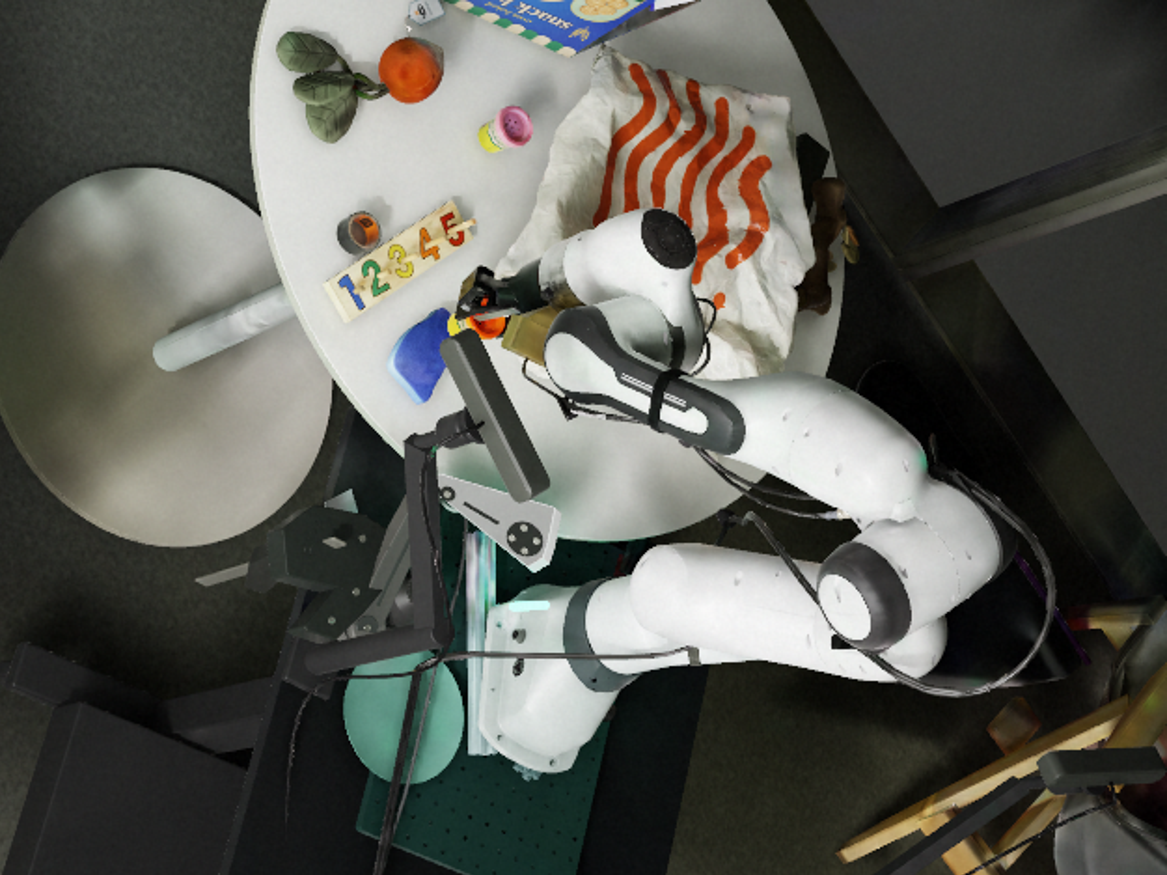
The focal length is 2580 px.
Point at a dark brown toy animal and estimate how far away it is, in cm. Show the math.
Position in the image: (821, 189)
Edges: (819, 314), (842, 179)
Apparent span = sqrt((842 - 819)^2 + (314 - 179)^2) = 137 px
Actual span: about 18.0 cm
Distance from the camera = focal length * actual span / apparent span = 2580 * 18.0 / 137 = 339.0 cm
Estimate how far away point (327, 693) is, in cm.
293.4
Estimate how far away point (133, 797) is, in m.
3.612
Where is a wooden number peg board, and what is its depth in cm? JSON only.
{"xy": [433, 247], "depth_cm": 304.8}
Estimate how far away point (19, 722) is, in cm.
380.8
